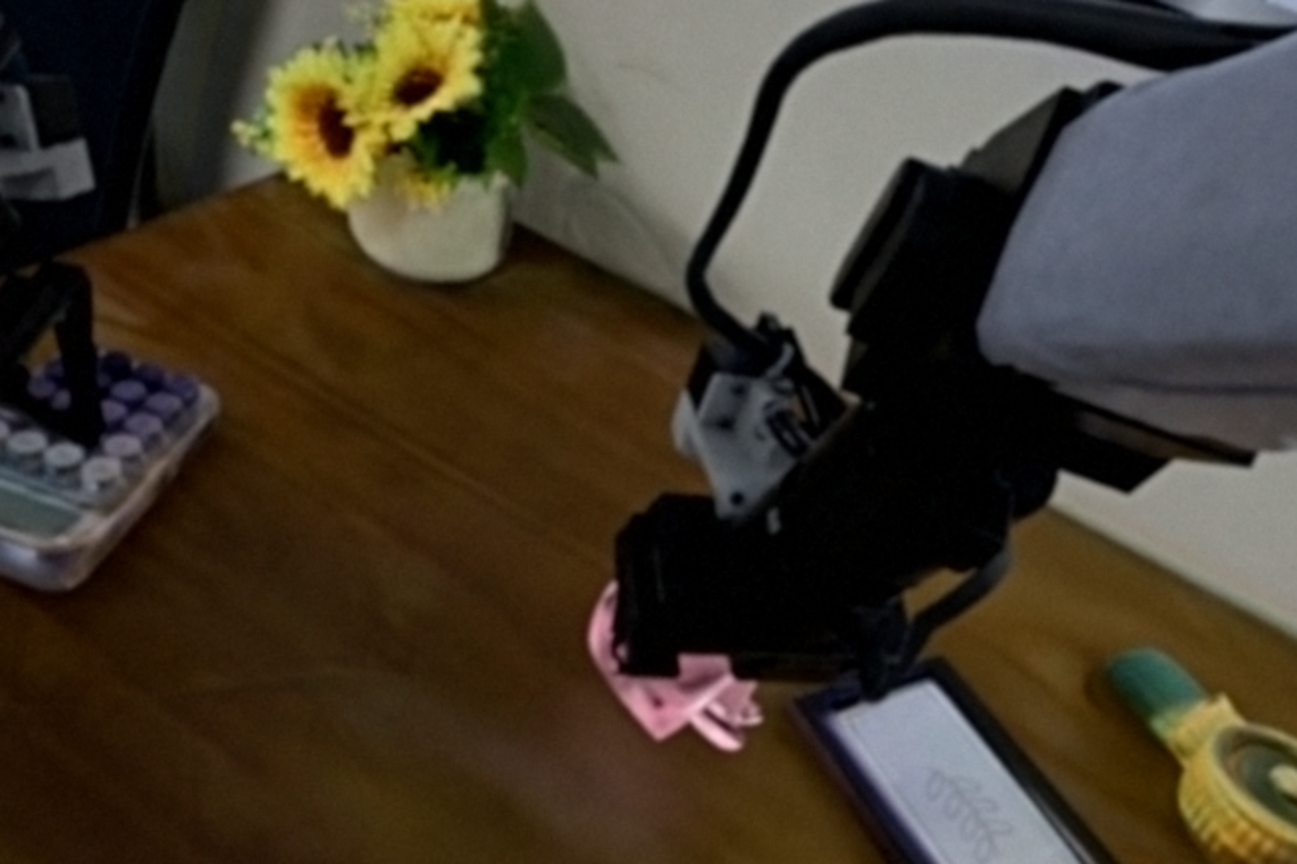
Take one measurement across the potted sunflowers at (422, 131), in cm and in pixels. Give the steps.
True size ~ 20.3 cm
Edge pixels: (328, 205), (553, 30)
Size in pixels = sqrt((553 - 328)**2 + (205 - 30)**2) = 285 px
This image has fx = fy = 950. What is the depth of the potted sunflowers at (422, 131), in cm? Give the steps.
Depth = focal length * true size / size in pixels = 950 * 20.3 / 285 = 67.7 cm
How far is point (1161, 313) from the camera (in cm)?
14.1
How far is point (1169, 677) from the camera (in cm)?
53.5
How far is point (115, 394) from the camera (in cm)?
50.9
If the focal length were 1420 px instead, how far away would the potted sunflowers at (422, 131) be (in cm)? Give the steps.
Depth = focal length * true size / size in pixels = 1420 * 20.3 / 285 = 101.1 cm
